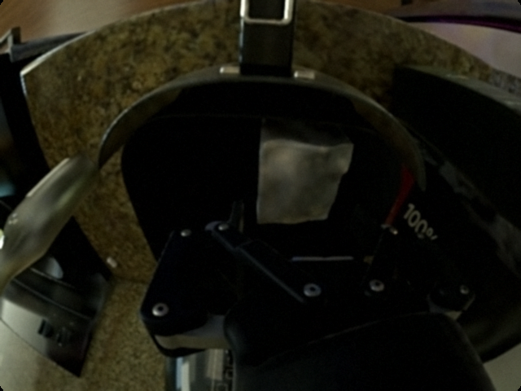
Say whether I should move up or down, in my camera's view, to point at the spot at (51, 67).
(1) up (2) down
1
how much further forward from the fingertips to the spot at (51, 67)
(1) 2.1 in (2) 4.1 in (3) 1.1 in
2
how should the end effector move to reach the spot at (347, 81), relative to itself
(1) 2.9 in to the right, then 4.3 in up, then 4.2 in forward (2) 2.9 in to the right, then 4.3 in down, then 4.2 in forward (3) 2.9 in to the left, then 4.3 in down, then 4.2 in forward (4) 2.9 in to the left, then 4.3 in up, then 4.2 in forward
1
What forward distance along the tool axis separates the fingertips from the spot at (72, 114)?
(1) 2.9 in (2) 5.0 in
2
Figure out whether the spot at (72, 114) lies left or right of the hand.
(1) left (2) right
1
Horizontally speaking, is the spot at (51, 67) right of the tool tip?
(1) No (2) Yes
1
